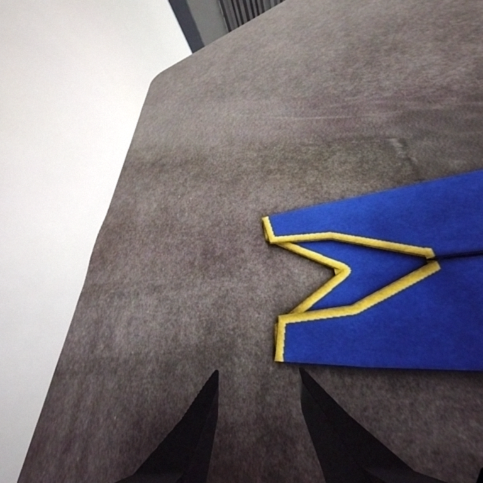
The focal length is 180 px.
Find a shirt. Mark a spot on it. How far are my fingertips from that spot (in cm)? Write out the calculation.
Where the fingertips would meet: at (258, 375), depth ≈ 11.4 cm
Shirt: at (412, 241), depth ≈ 17.4 cm
Forward = object depth - fingertip depth = 17.4 - 11.4 = 6.0 cm
Right of the fingertips ≈ 15.0 cm
Down from the fingertips ≈ -8.3 cm
Straight-line distance = sqrt(forward^2 + right^2 + down^2) = sqrt(6.0^2 + 15.0^2 + (-8.3)^2) = 18.2 cm
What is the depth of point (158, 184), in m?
0.38
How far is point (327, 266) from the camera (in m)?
0.20
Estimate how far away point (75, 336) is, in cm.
29.0
